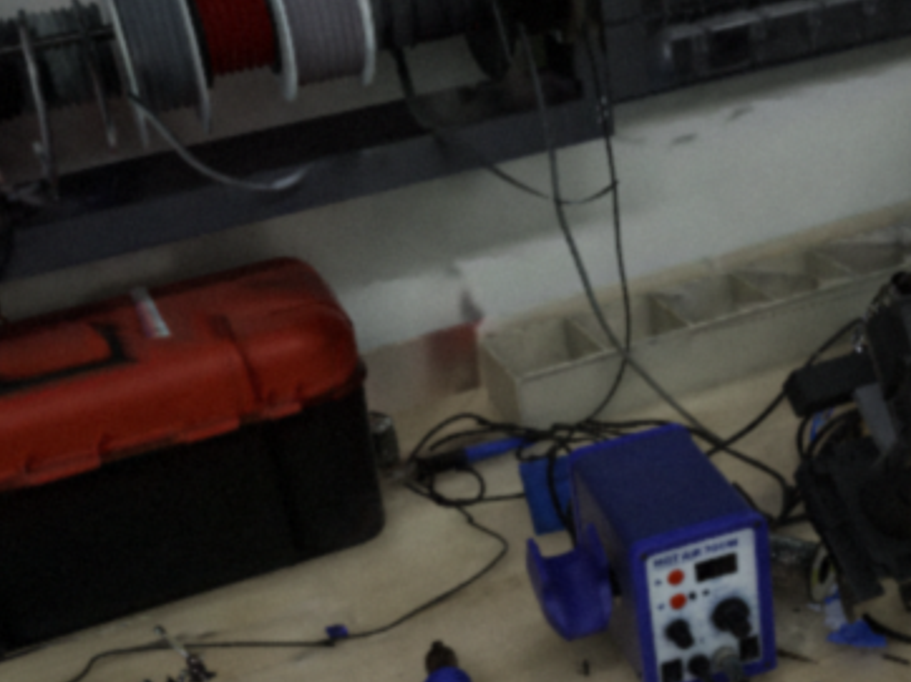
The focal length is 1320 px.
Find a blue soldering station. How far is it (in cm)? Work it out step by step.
Position in the image: (660, 590)
Endpoints: (529, 578), (769, 562)
Span in the image = √((769 − 529)² + (578 − 562)²) = 241 px
Physical span ≈ 16.6 cm
Distance = focal length × physical span ÷ span in the image = 1320 × 16.6 ÷ 241 = 90.9 cm
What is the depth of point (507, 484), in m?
1.240
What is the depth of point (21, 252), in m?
1.057
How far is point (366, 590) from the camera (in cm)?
111.4
